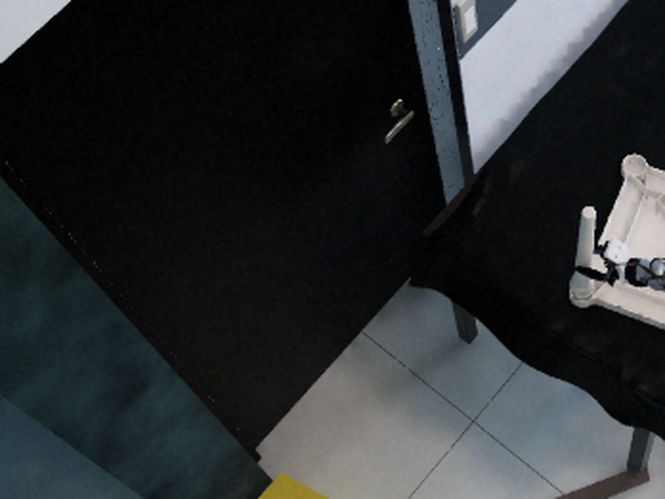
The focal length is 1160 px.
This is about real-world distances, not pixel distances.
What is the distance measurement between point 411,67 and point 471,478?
4.053 feet

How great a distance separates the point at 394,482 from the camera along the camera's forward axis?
3360mm

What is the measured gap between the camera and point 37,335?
194.4 centimetres

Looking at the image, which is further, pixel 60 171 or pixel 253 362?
pixel 253 362

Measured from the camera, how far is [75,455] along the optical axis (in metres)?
3.56

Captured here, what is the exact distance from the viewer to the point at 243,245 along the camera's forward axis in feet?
8.77

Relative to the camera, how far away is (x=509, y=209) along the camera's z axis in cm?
283.1

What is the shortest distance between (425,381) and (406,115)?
3.216 ft

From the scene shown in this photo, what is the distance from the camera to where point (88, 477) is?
11.580 ft

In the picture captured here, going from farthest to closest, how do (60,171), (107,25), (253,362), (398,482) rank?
1. (398,482)
2. (253,362)
3. (60,171)
4. (107,25)

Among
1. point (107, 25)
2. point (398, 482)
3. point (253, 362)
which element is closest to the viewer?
point (107, 25)

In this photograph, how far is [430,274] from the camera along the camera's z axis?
9.565 feet

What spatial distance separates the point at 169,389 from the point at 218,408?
2.008 ft

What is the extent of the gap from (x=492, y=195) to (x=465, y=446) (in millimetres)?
866

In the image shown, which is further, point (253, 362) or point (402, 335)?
point (402, 335)

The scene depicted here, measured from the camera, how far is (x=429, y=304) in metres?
3.57

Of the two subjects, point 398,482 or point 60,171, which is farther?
point 398,482

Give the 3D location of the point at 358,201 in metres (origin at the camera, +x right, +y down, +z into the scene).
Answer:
(0.067, -0.124, 3.000)

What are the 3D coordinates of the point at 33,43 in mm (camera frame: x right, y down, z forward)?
(-457, -316, 1782)

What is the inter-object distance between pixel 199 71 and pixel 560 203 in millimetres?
1069

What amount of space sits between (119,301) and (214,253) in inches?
12.18

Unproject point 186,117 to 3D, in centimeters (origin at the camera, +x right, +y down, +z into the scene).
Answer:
(-27.7, -25.0, 220.1)

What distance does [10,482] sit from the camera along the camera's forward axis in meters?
3.57
